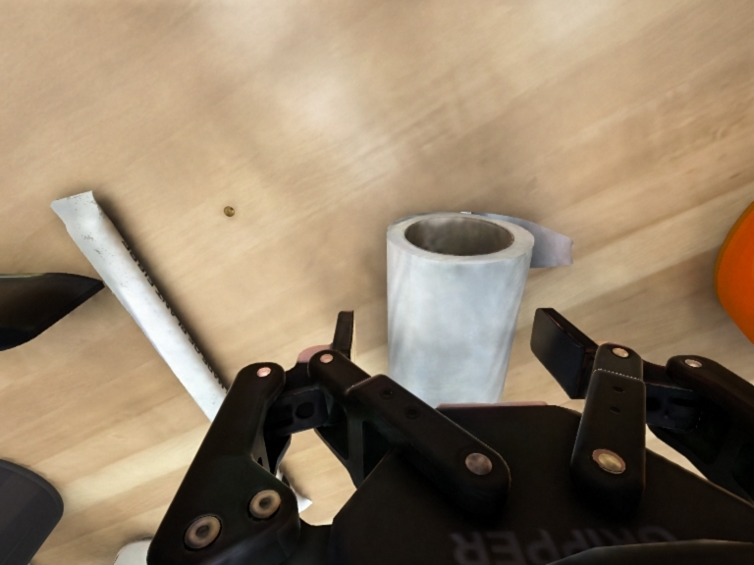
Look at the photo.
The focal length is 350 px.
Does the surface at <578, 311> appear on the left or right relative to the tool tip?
Right.
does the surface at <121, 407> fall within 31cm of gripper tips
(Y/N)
Y.
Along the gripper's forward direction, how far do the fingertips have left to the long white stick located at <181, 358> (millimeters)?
5mm.
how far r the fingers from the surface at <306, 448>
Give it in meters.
0.138m.
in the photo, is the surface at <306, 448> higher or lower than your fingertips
Lower.
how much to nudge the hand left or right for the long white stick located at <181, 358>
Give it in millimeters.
130mm left.
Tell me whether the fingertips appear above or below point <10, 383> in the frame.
Above.
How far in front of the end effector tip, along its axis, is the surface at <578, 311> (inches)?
0.5in.
